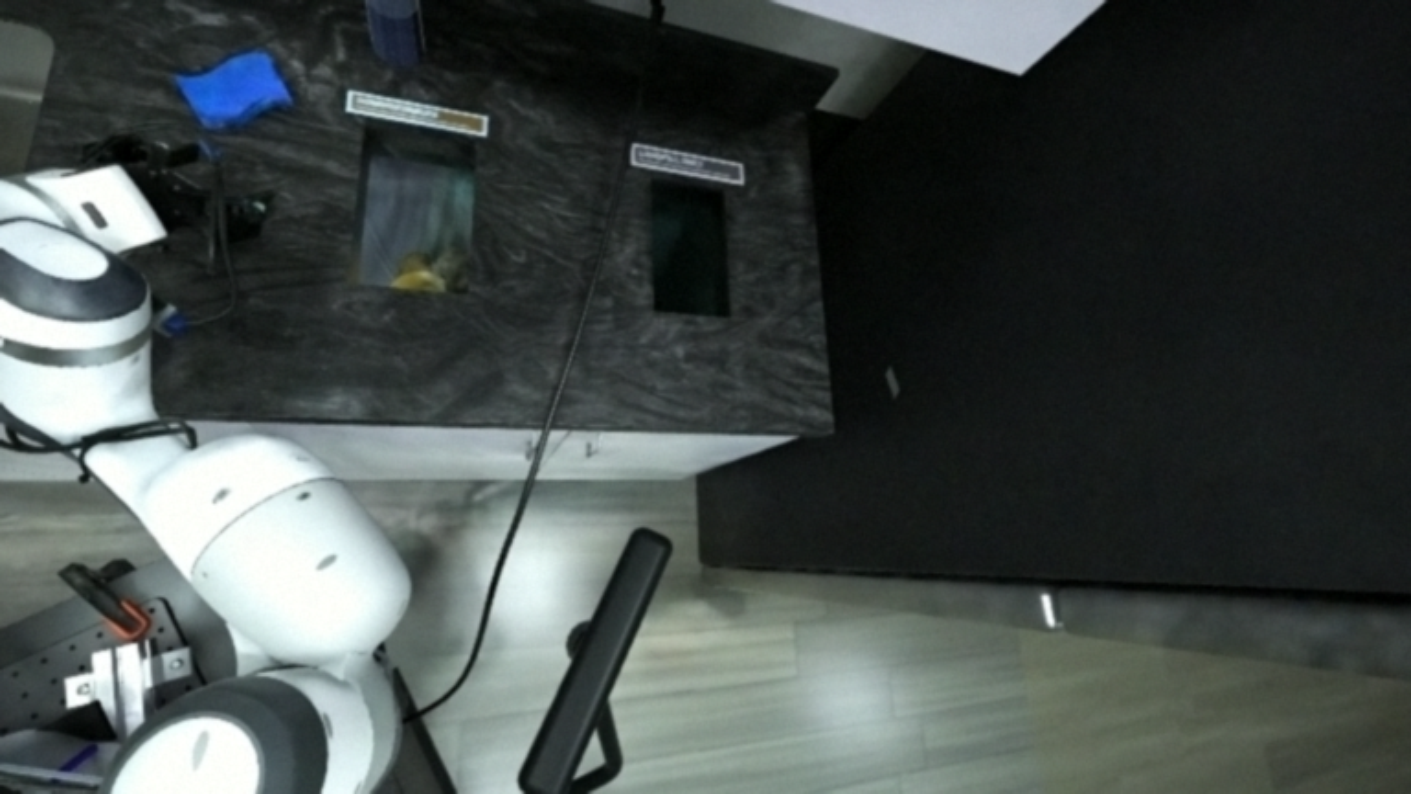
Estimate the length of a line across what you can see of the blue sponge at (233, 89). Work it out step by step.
Physical size ≈ 7.7 cm
Opposite edges: (223, 64), (246, 122)
Size in pixels = sqrt((246 - 223)^2 + (122 - 64)^2) = 62 px
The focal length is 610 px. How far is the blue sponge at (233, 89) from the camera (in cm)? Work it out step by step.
Depth = focal length * physical size / size in pixels = 610 * 7.7 / 62 = 75.8 cm
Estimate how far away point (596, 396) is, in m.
0.87
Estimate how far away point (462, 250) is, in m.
1.26
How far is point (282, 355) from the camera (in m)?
0.75
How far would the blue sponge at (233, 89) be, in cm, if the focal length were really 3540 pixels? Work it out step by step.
Depth = focal length * physical size / size in pixels = 3540 * 7.7 / 62 = 439.6 cm
